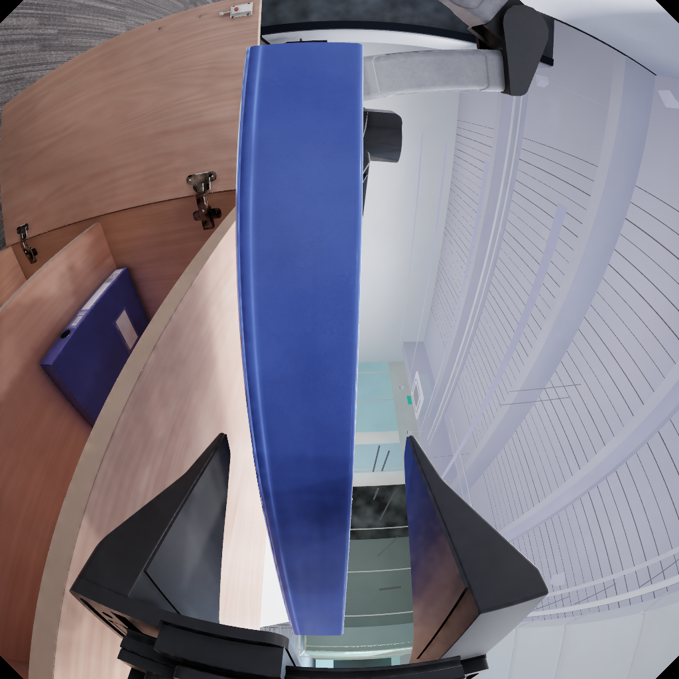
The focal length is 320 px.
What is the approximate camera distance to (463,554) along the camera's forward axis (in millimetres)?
67

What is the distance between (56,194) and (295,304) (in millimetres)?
851

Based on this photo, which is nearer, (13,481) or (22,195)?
(13,481)

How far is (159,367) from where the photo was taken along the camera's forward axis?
0.655ft

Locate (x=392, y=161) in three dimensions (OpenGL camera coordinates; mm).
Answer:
(69, 230, -365)

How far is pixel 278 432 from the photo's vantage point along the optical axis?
0.340ft

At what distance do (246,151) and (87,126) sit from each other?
2.538ft

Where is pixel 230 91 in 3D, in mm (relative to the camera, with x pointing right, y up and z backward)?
(-204, 464, -447)

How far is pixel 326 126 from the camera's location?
7.6 cm

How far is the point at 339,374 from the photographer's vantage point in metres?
0.098

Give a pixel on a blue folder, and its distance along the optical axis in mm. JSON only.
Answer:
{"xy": [322, 172], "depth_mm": 81}

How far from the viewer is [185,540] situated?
0.260ft

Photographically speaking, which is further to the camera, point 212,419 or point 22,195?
point 22,195

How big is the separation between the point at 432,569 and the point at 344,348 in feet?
0.253

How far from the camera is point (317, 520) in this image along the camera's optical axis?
117 millimetres

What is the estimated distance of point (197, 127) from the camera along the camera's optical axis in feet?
1.555

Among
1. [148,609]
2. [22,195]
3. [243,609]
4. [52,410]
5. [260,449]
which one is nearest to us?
[148,609]

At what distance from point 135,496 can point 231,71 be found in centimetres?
66.6
